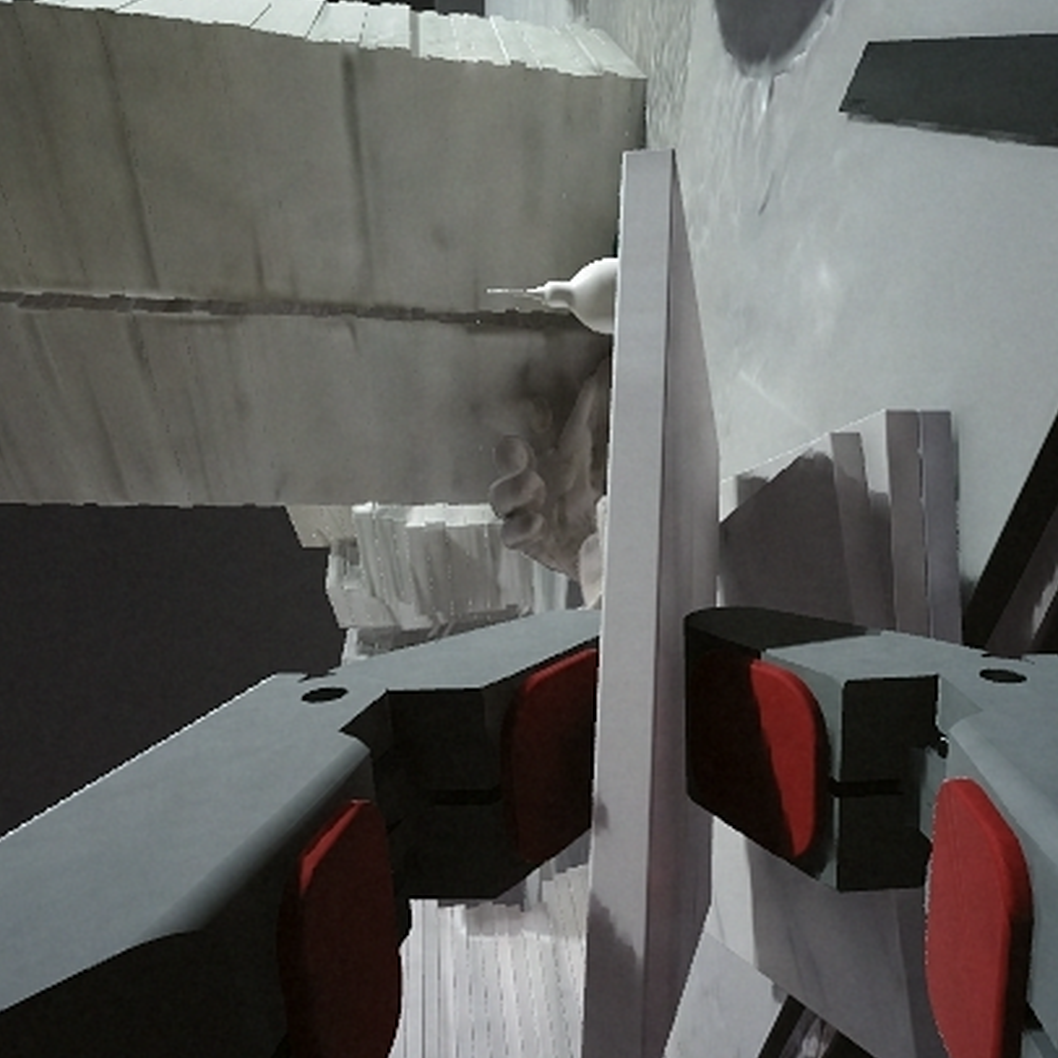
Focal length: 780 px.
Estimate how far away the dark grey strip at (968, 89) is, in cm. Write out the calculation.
Real span ≈ 2.0 cm
Edge pixels: (968, 36), (968, 127)
Span in the image = 127 - 36 = 91 px
Depth = focal length · real span / span in the image = 780 · 2.0 / 91 = 17.1 cm
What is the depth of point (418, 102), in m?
0.46
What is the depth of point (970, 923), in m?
0.08
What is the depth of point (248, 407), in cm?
56.4
